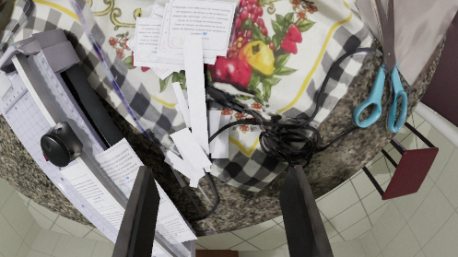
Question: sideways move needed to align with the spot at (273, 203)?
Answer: 3.8 in right

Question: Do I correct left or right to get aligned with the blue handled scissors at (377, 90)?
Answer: right

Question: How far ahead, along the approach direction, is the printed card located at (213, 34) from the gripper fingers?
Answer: about 5.8 in

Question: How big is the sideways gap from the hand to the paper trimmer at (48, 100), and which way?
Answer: 6.5 in left

